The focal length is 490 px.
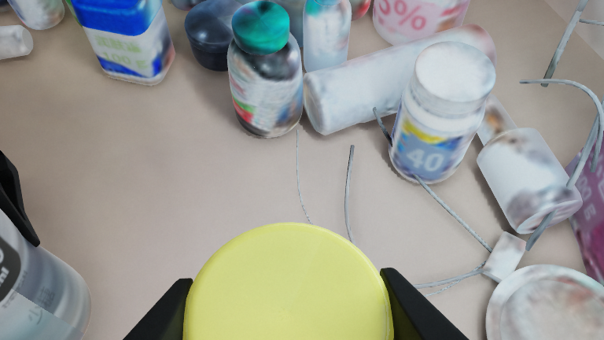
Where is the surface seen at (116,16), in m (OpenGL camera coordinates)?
(-0.150, 0.123, -0.397)

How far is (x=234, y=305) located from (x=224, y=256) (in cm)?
1.1

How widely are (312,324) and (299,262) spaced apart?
1.3cm

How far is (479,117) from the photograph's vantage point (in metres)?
0.345

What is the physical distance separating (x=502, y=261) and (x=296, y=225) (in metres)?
0.302

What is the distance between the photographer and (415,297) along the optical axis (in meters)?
0.091

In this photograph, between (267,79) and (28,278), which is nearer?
(28,278)

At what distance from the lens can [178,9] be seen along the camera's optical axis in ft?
1.716

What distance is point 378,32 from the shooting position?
50.1 centimetres

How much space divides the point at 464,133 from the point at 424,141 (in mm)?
28

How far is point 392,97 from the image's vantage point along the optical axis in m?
0.409

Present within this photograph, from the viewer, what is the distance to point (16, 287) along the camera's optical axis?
25.1 cm

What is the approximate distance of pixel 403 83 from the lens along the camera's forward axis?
40.7cm

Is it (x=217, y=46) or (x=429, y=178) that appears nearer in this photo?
(x=429, y=178)

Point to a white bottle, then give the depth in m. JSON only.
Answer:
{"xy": [435, 145], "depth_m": 0.357}

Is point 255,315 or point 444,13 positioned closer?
point 255,315

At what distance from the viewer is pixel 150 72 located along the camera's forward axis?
17.80 inches

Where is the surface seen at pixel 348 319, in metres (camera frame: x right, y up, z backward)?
(0.009, -0.028, -0.094)
